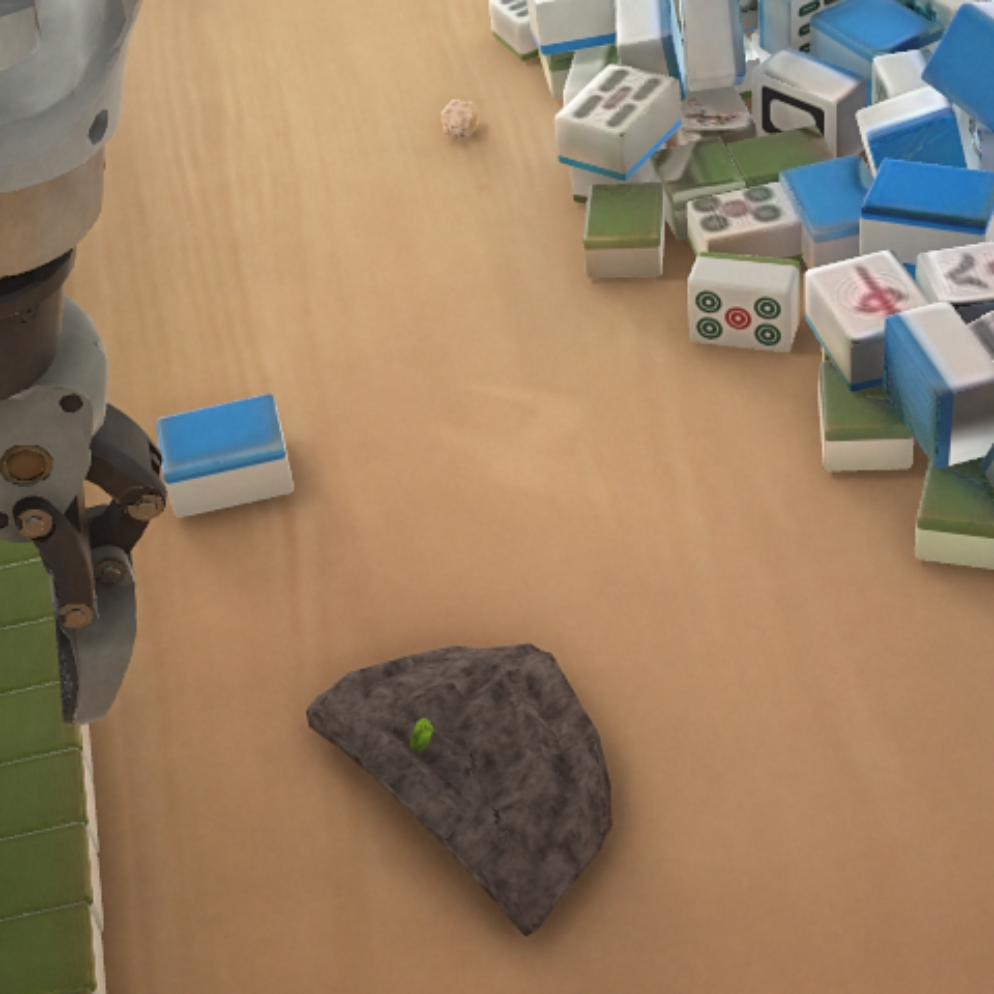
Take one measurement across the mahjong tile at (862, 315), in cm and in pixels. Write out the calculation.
Real size ≈ 3.6 cm
Edges: (820, 342), (915, 283)
Size in the image = √((915 - 820)² + (342 - 283)²) = 112 px
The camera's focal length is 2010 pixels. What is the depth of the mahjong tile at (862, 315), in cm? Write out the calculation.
Distance = focal length · real size / size in the image = 2010 · 3.6 / 112 = 64.6 cm
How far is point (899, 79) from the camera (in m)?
0.750
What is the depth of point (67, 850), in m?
0.583
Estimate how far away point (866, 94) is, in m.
0.776
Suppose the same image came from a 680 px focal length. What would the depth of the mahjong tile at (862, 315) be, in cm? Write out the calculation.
Distance = focal length · real size / size in the image = 680 · 3.6 / 112 = 21.9 cm
